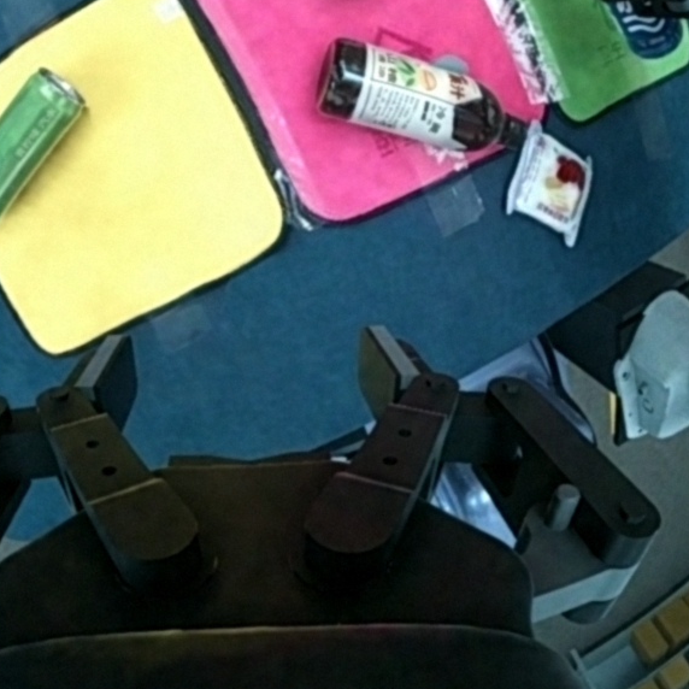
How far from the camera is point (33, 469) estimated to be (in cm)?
9.4

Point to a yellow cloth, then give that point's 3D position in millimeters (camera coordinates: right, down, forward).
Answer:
(155, 235), at (-168, -96, 394)

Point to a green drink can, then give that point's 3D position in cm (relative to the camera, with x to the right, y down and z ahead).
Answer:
(52,98), at (-22.1, -18.6, 27.9)

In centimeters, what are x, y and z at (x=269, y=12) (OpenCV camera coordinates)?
(-5.5, -28.4, 33.4)

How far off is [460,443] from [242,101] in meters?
0.358

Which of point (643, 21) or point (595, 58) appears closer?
point (643, 21)

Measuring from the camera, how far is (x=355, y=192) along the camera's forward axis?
0.416 meters

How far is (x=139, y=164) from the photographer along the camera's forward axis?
14.35 inches

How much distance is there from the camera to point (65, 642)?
0.088ft

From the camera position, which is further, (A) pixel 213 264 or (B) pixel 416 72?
(A) pixel 213 264

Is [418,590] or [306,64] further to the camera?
[306,64]

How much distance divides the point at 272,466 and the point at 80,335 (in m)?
0.412

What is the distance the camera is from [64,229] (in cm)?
37.2

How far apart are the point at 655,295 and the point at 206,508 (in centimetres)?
66.7

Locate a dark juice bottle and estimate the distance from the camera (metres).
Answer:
(449, 94), 0.334 metres

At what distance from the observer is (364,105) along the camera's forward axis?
0.330 meters

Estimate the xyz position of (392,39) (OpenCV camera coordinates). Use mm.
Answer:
(54, -270, 366)

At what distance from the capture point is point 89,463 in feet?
0.232

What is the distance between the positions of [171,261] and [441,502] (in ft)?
1.753

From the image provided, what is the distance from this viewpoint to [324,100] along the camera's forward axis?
12.96 inches
